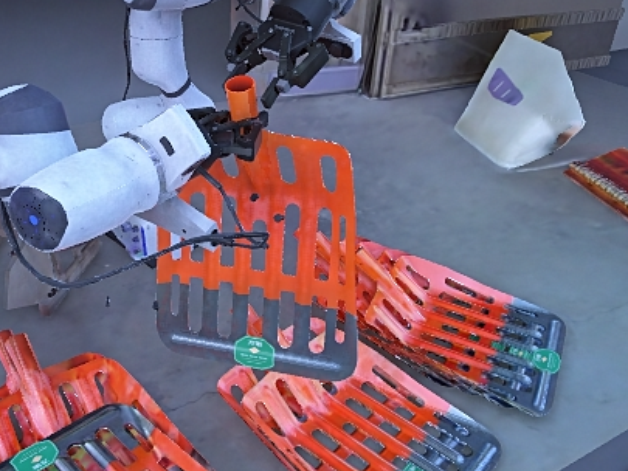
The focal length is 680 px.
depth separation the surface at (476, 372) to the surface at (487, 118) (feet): 2.8
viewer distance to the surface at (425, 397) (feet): 4.2
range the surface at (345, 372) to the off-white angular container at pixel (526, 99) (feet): 4.7
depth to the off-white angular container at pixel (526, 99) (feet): 7.1
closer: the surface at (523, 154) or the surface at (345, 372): surface at (345, 372)
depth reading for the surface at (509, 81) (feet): 7.5
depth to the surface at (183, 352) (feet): 3.6
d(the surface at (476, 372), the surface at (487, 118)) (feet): 3.6
